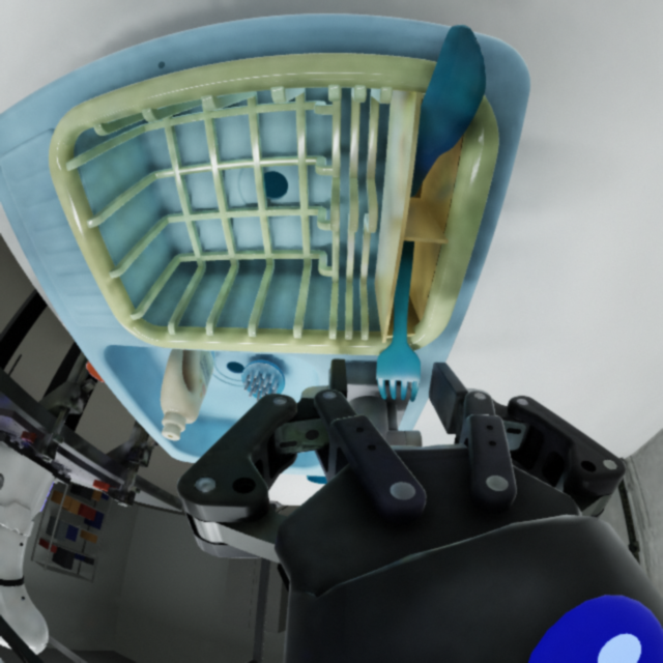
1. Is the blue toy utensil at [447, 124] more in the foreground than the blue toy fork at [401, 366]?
yes
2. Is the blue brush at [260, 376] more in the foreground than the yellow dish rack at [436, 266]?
no
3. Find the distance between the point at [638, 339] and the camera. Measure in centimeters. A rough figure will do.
The point at [638, 339] sits about 30 cm away.
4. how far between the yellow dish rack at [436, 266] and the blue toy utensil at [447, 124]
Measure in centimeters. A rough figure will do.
I'd say 7 cm.
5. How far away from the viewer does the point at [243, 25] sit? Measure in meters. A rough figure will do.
0.07 m.
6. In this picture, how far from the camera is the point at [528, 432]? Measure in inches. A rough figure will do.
5 in, roughly.
